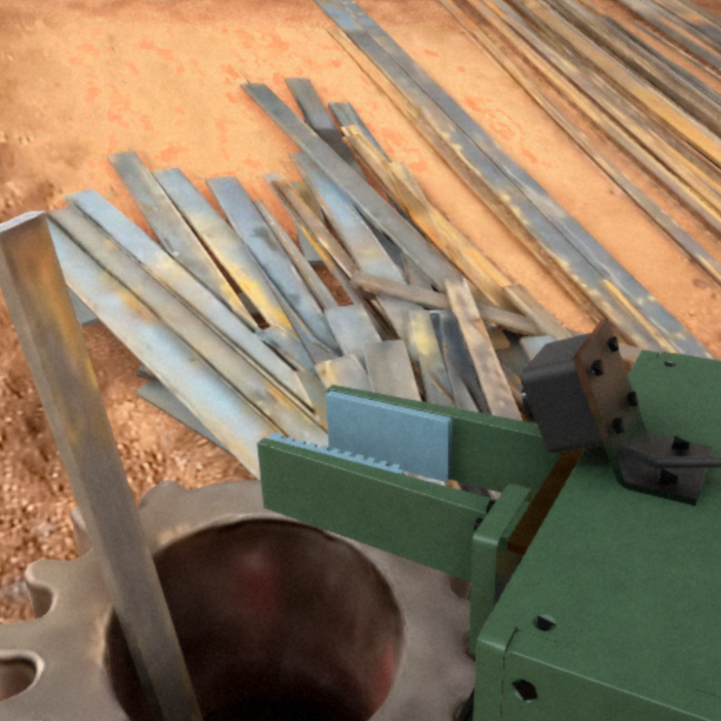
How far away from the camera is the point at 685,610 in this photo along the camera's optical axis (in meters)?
0.153

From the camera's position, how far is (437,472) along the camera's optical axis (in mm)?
257

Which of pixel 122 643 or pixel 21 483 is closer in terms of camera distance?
pixel 122 643

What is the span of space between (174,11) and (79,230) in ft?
2.119

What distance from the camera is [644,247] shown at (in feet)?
2.692

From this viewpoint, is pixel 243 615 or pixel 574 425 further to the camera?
pixel 243 615

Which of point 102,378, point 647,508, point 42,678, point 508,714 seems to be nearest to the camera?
point 508,714

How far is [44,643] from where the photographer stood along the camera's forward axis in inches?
11.34

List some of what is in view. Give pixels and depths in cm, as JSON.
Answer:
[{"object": "flat metal bar", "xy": [110, 509], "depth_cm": 28.9}]

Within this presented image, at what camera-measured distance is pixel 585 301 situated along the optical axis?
735 millimetres

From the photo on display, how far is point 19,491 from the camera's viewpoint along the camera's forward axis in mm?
532

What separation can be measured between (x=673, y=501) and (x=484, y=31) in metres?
1.262

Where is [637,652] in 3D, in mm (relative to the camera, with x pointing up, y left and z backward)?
(-54, -52, -144)

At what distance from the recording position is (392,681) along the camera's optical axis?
0.326 meters

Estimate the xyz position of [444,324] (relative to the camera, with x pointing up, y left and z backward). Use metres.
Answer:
(0.028, -0.066, -0.620)

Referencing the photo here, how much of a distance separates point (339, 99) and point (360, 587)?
0.816m

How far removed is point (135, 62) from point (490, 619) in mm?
1063

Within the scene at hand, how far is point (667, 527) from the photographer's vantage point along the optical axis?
0.178 m
